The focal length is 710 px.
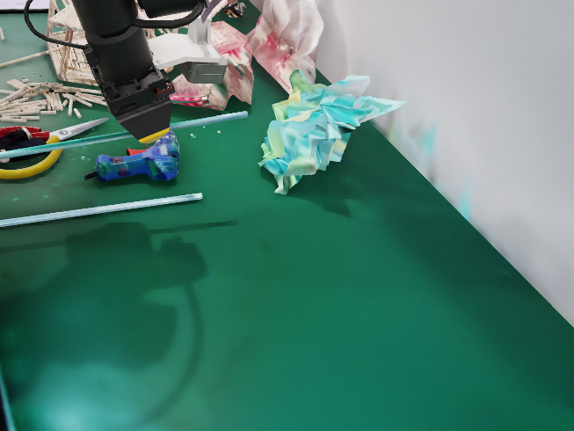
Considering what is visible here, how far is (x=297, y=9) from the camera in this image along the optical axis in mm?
1165

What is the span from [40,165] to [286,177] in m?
0.305

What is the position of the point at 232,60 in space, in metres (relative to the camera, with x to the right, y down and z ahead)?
(-0.081, -0.231, 1.064)

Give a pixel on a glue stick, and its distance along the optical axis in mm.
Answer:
[23, 150], 742 mm

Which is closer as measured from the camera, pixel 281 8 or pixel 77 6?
pixel 77 6

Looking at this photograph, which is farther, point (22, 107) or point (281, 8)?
point (281, 8)

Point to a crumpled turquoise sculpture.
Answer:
[316,121]

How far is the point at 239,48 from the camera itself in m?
1.101

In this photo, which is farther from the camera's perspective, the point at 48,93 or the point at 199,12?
the point at 48,93

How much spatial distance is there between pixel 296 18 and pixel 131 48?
529 millimetres

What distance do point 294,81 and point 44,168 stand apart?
15.09 inches

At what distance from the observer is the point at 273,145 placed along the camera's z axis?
0.978 meters

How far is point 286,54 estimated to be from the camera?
1172 mm

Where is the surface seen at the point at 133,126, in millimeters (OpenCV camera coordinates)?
(-161, -93, 745)

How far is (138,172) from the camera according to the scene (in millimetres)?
894

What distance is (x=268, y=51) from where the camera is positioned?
1190 mm

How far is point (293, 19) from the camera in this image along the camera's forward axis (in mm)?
1173

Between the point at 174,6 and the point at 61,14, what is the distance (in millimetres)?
402

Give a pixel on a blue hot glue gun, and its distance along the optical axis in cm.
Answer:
[159,164], 88.6 cm

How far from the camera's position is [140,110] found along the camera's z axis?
740 millimetres
